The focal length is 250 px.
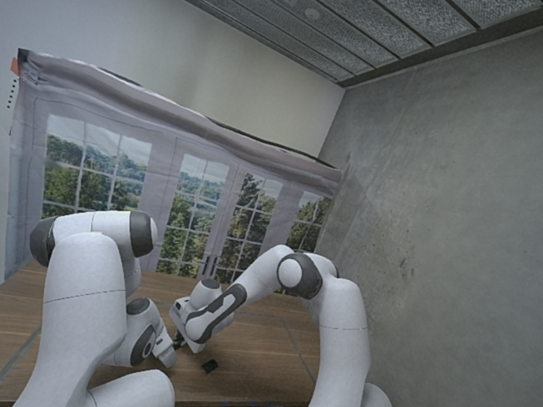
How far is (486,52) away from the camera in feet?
3.56

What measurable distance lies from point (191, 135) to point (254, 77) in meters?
0.89

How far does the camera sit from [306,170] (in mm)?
1485

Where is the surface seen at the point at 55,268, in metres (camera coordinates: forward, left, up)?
(0.356, 0.329, -0.100)

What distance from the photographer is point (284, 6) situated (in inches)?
51.57

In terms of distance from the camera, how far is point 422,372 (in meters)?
0.88

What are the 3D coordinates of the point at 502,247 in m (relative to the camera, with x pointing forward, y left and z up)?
(0.807, -0.737, -0.142)

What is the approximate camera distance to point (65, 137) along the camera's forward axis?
1.04 m

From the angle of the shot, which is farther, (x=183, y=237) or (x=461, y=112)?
(x=183, y=237)

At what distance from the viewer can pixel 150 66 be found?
1.64 meters

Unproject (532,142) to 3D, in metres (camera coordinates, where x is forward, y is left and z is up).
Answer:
(0.836, -0.839, 0.194)

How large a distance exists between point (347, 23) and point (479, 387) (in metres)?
1.55

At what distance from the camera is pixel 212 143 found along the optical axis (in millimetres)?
1267

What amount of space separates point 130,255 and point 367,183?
1.31 metres

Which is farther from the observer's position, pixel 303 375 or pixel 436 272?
pixel 303 375

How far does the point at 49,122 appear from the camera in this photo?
3.307 feet

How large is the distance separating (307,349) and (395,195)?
0.89m

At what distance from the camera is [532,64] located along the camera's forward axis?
0.92m

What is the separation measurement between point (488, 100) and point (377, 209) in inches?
24.07

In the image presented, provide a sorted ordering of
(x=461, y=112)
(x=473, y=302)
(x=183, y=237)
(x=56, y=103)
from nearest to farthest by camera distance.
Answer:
1. (x=473, y=302)
2. (x=56, y=103)
3. (x=461, y=112)
4. (x=183, y=237)

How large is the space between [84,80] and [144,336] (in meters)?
1.04

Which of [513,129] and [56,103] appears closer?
[513,129]

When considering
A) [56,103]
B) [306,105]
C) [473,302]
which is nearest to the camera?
[473,302]
